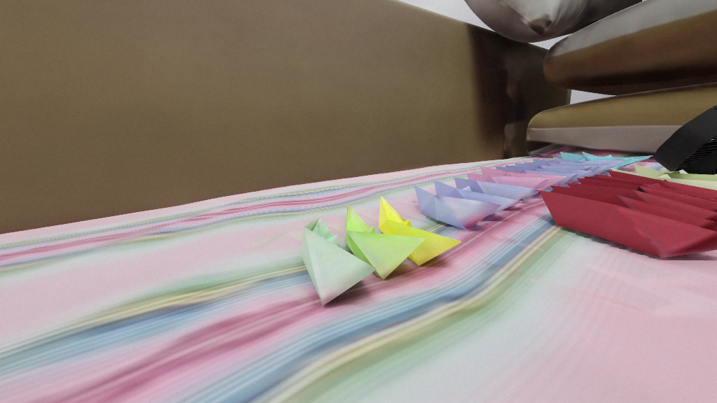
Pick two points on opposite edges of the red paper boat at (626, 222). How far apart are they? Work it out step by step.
Real size ≈ 2.3 cm
Endpoints: (621, 244), (630, 208)
Size in pixels = √((630 − 621)² + (244 − 208)²) = 37 px
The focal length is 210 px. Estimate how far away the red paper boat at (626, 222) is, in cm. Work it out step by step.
Depth = focal length × real size ÷ size in pixels = 210 × 2.3 ÷ 37 = 13.1 cm
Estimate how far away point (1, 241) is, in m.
0.195
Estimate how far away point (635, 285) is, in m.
0.108
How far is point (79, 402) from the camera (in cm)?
6.3
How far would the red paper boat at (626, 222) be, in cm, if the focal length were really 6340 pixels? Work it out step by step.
Depth = focal length × real size ÷ size in pixels = 6340 × 2.3 ÷ 37 = 394.1 cm
